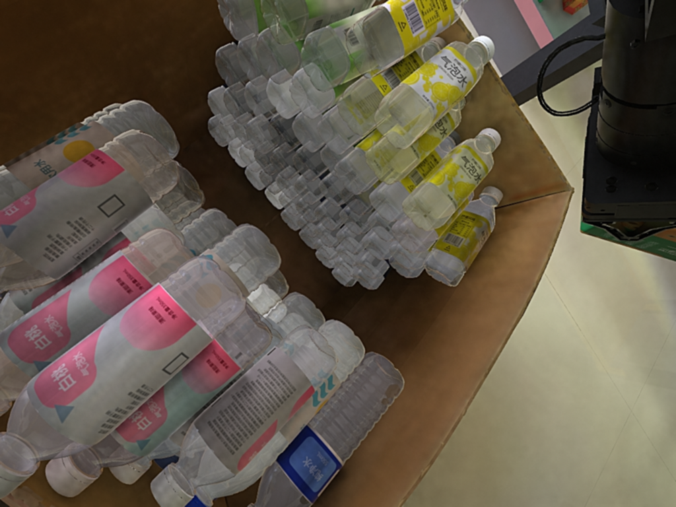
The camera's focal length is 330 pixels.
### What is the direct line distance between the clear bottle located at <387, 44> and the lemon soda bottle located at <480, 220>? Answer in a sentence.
The straight-line distance between the clear bottle located at <387, 44> and the lemon soda bottle located at <480, 220> is 27.8 cm.

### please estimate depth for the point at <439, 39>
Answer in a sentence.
The picture puts the point at <439, 39> at a depth of 42.6 cm.

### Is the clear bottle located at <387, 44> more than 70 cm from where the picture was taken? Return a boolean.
false

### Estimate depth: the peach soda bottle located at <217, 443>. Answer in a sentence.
Measured from the camera, the peach soda bottle located at <217, 443> is 25.1 cm away.

